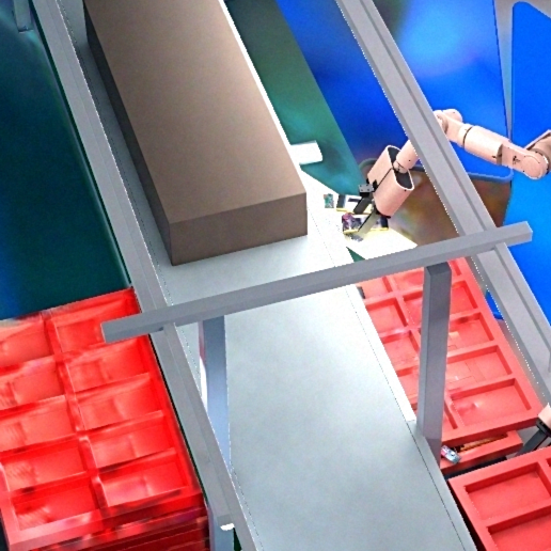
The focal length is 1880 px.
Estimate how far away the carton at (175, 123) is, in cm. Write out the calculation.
Actual size ≈ 31.5 cm
Opposite edges: (126, 142), (260, 91)
Size in pixels = √((260 - 126)² + (142 - 91)²) = 143 px
Distance = focal length · actual size / size in pixels = 1880 · 31.5 / 143 = 414.1 cm
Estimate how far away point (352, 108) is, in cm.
542.1
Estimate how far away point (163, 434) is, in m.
3.963
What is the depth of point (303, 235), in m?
4.030
